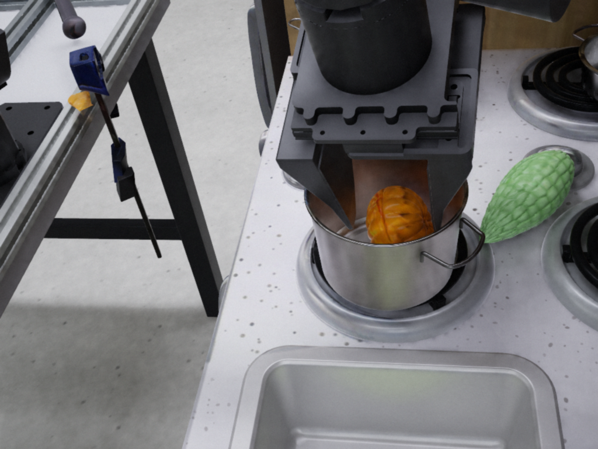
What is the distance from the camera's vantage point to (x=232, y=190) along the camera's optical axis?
1.481 meters

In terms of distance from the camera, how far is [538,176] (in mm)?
456

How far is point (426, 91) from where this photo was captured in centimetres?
32.3

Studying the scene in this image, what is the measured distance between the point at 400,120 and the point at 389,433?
218 mm

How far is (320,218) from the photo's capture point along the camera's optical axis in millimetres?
434

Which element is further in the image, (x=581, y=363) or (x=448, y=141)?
(x=581, y=363)

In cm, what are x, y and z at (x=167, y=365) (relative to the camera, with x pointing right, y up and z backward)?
(-22.1, -23.8, -117.1)

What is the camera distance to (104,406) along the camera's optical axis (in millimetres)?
1127

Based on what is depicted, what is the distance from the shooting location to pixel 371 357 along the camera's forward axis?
16.21 inches

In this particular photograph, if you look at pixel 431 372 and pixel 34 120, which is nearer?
pixel 431 372

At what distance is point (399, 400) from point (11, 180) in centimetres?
37.6

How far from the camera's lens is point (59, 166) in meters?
0.595

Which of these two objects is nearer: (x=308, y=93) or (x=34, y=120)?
(x=308, y=93)

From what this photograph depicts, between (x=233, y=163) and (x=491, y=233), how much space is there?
3.734 ft

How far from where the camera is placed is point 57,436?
3.597 feet

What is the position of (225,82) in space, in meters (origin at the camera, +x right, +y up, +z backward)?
(-0.191, 0.366, -1.793)

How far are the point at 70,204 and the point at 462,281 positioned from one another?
122.5 cm
